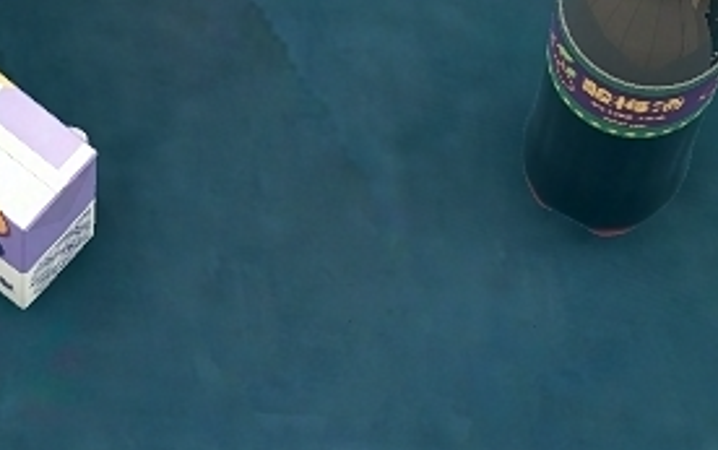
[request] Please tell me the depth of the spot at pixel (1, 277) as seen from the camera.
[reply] 6 ft
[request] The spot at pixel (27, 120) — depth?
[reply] 5 ft
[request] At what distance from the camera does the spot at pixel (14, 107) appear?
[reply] 5 ft
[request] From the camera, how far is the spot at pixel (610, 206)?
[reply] 6 ft
